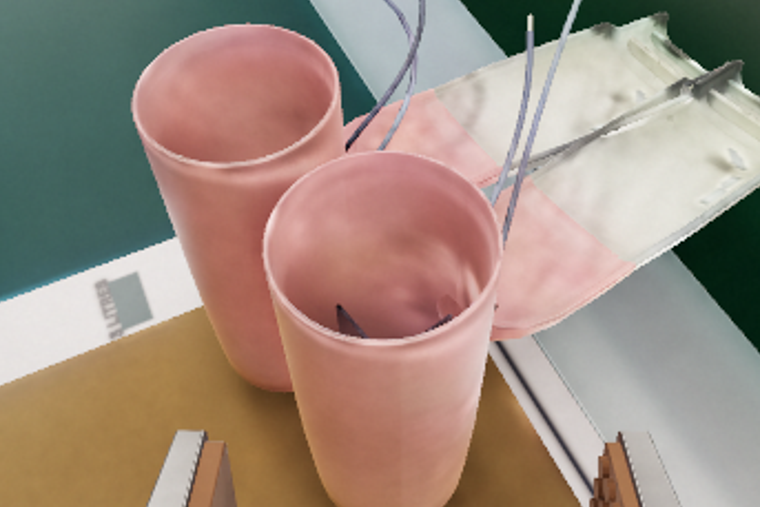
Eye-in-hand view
1. Are the gripper fingertips closer than 0.14 metres to the point at x=7, y=160?
No.
2. What's the distance from the claw tips to the point at x=340, y=490?
0.055 metres, roughly.
